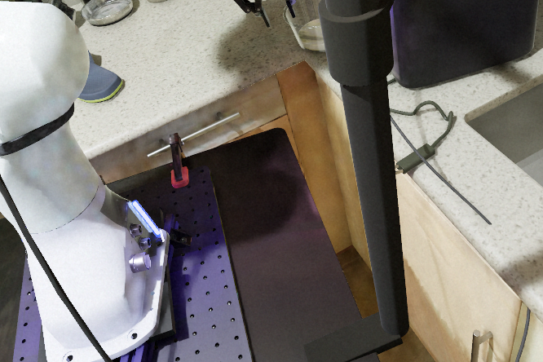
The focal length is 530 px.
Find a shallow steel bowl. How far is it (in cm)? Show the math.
Location: (113, 7)
Edge pixels: (82, 17), (132, 1)
Span in the image = √((132 − 82)² + (17 − 1)²) = 52 px
Actual span ≈ 12.5 cm
Distance from the camera = focal length × actual span / span in the image = 530 × 12.5 / 52 = 127.4 cm
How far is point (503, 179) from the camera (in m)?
0.747
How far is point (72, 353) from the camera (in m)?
0.638
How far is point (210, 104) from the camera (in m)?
1.069
